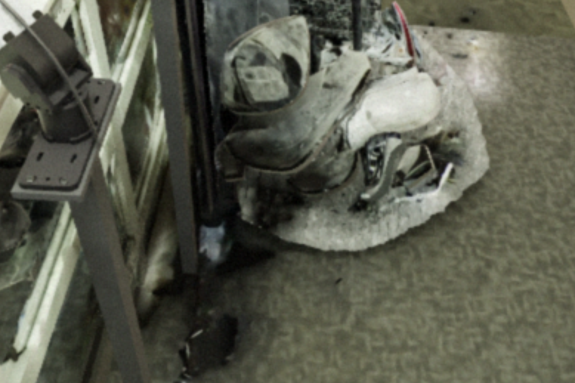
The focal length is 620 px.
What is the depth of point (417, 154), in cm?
206.3
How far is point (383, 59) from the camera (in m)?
2.126
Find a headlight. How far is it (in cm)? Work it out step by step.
Pixel: (257, 77)
Edge pixels: (265, 23), (265, 113)
Apparent size = 113 - 23 = 90 px
True size ≈ 24.6 cm
Distance from the camera = focal length · true size / apparent size = 620 · 24.6 / 90 = 169.5 cm
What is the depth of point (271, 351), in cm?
188.6
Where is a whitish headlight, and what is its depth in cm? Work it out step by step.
Pixel: (395, 116)
Edge pixels: (394, 86), (409, 130)
Apparent size = √((409 - 394)² + (130 - 86)²) = 46 px
True size ≈ 15.6 cm
Distance from the camera = focal length · true size / apparent size = 620 · 15.6 / 46 = 210.3 cm
